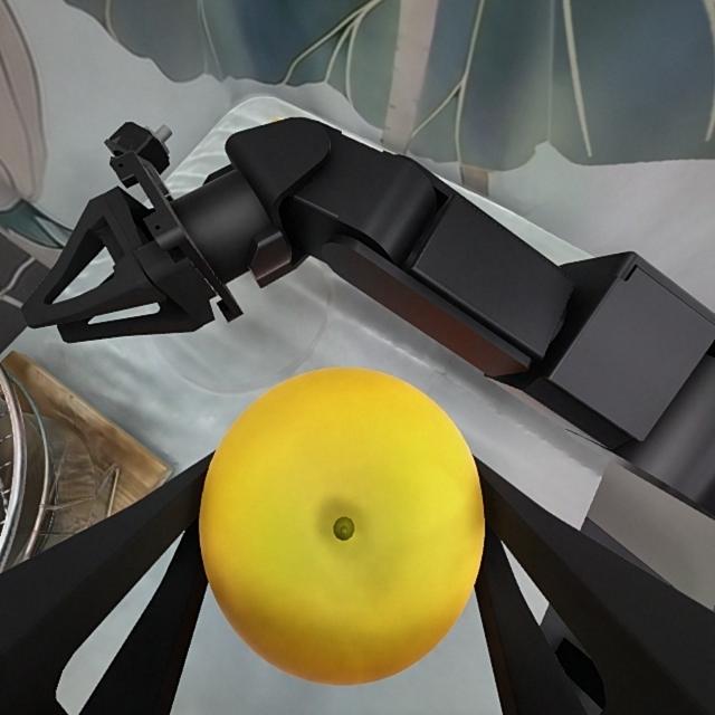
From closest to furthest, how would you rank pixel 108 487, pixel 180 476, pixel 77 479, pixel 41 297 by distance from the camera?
pixel 180 476 < pixel 41 297 < pixel 77 479 < pixel 108 487

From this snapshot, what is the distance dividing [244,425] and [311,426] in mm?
18

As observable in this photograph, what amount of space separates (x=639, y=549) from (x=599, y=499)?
0.156 m

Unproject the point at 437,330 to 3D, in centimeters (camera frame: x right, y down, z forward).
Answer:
(5.4, -1.8, 24.0)

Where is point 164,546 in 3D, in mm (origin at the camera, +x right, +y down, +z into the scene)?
(-38, 38, 71)

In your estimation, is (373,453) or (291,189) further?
(291,189)

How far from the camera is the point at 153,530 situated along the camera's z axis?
0.220ft

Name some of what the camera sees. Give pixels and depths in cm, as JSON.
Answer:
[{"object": "round silver wire grill mesh", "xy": [17, 423], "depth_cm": 19.6}]

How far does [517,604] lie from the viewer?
3.26 inches

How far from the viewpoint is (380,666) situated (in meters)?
0.070

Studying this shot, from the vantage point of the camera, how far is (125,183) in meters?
0.184

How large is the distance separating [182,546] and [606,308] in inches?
9.32

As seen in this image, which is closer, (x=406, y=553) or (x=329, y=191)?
(x=406, y=553)

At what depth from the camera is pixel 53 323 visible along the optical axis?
19.9cm

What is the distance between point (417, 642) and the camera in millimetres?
71

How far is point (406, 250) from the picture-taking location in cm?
21.9

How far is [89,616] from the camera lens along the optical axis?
0.052 meters

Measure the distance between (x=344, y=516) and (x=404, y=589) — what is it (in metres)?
0.018
